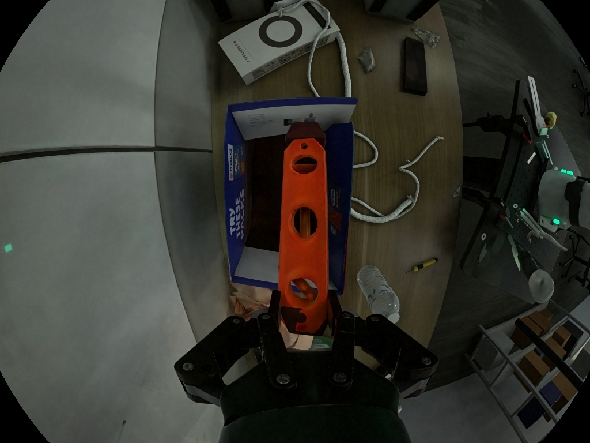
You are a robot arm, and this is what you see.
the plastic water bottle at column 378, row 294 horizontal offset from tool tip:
Right by 6 inches
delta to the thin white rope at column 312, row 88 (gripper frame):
Right by 1 inch, up by 12 inches, forward by 12 inches
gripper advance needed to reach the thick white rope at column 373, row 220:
13 inches
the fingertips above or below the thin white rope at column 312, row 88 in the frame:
Below
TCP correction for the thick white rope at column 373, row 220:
Right by 7 inches, up by 0 inches
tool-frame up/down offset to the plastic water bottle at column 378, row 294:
Down by 5 inches
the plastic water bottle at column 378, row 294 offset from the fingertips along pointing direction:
9 inches
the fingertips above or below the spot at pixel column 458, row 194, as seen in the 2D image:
Below
